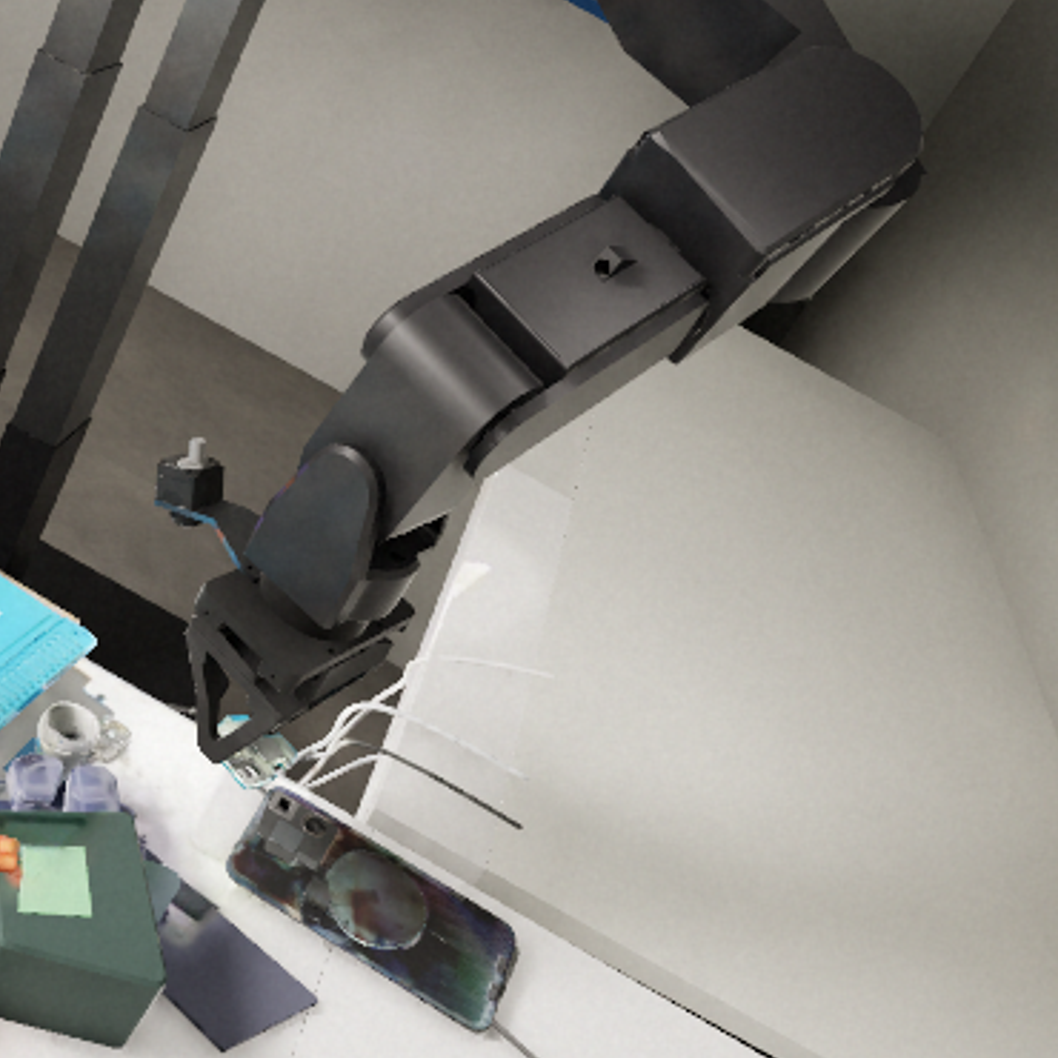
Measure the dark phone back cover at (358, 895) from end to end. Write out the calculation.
Real span ≈ 15.9 cm
Edge pixels: (246, 826), (503, 984)
Span in pixels = √((503 - 246)² + (984 - 826)²) = 302 px
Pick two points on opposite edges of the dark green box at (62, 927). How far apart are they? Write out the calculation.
Real span ≈ 9.3 cm
Edge pixels: (62, 812), (62, 1034)
Span in pixels = 1034 - 812 = 222 px
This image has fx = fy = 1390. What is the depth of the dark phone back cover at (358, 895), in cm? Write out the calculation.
Depth = focal length × real span / span in pixels = 1390 × 15.9 / 302 = 73.2 cm
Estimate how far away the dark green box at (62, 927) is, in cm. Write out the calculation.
Depth = focal length × real span / span in pixels = 1390 × 9.3 / 222 = 58.2 cm
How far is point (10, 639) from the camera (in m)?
0.744
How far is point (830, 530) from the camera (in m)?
1.473
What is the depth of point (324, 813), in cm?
77.6
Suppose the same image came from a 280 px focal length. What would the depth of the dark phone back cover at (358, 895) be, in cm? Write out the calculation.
Depth = focal length × real span / span in pixels = 280 × 15.9 / 302 = 14.7 cm
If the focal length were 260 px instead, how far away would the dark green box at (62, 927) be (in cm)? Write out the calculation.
Depth = focal length × real span / span in pixels = 260 × 9.3 / 222 = 10.9 cm
